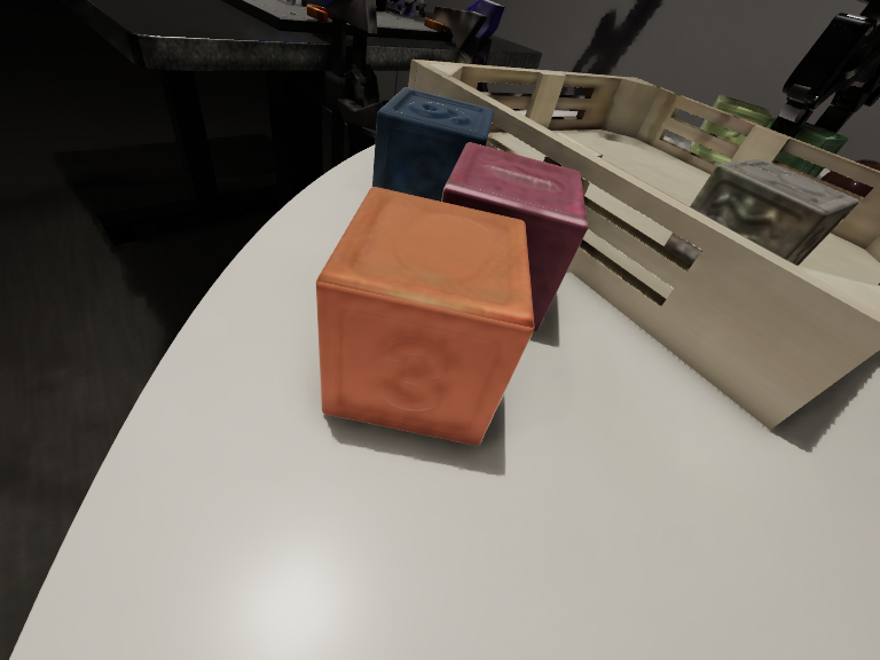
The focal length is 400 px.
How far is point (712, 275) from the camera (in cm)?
16.1
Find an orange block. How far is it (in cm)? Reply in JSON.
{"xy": [407, 297], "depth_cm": 9.2}
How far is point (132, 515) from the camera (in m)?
0.10
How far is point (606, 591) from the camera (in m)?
0.10
